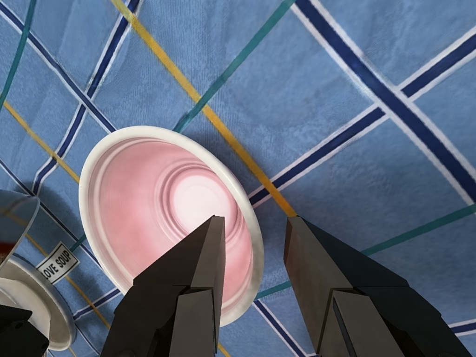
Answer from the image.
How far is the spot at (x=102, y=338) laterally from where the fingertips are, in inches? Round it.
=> Something like 9 inches left.
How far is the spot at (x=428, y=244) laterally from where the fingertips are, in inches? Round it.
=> Something like 4 inches right.
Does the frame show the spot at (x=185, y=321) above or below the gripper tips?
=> The spot at (x=185, y=321) appears below the gripper tips in the frame.
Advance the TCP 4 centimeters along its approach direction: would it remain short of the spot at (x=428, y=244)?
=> no
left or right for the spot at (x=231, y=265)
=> The spot at (x=231, y=265)? left.
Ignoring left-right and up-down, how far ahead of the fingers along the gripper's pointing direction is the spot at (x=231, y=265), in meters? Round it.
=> 0.02 meters from the fingertips.
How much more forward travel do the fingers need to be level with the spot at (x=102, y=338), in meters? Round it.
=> Still 0.10 meters.
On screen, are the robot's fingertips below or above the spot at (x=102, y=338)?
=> In the picture, the robot's fingertips are above the spot at (x=102, y=338).
